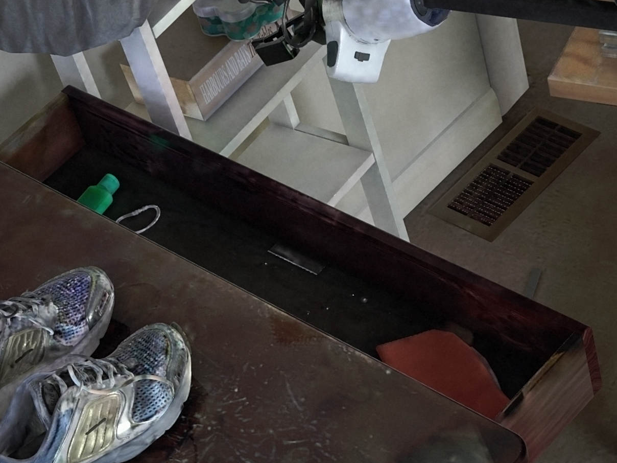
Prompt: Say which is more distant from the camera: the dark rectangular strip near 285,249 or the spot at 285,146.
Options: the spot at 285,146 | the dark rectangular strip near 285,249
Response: the spot at 285,146

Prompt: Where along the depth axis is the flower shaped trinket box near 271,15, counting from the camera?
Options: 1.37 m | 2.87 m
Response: 2.87 m

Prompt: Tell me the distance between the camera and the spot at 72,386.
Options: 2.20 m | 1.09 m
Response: 2.20 m

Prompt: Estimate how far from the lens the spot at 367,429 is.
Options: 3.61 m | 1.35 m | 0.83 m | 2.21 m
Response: 2.21 m

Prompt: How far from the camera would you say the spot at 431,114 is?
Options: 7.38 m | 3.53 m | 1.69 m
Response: 3.53 m

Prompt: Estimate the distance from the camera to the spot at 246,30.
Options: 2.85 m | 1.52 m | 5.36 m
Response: 2.85 m

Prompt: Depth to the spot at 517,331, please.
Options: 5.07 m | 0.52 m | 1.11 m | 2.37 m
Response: 2.37 m

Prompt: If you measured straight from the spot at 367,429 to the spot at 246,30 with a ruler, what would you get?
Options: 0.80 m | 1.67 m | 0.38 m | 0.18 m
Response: 0.80 m

